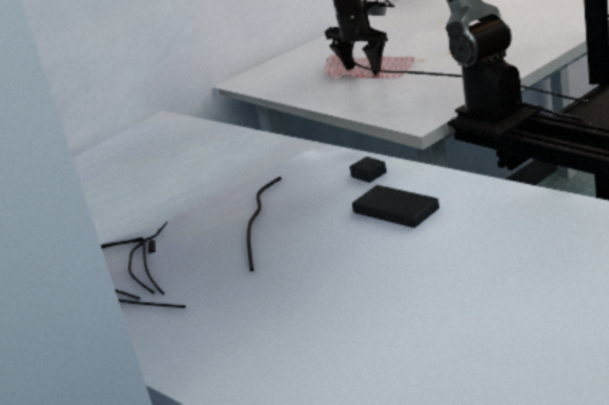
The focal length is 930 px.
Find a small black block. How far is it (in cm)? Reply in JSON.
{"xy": [365, 171], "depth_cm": 147.2}
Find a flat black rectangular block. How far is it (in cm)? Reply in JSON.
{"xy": [425, 206], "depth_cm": 134.0}
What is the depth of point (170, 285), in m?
1.311
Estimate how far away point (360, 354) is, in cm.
109.0
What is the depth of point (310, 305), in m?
1.200
